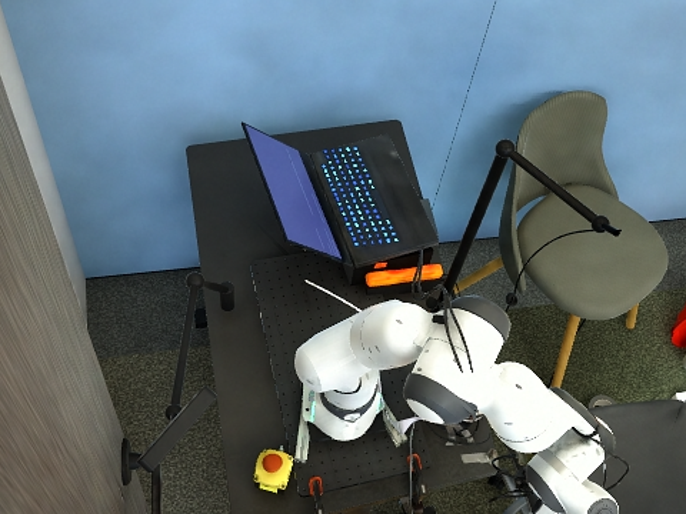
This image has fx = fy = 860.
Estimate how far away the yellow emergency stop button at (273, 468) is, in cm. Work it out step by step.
Actual span: about 10.9 cm
Edges: (267, 491), (280, 445)
Apparent span = sqrt((280 - 267)^2 + (491 - 445)^2) = 48 px
Distance = focal length * actual span / apparent span = 860 * 10.9 / 48 = 195.3 cm
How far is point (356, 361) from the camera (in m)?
1.605
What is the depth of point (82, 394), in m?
1.222
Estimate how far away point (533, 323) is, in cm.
306.2
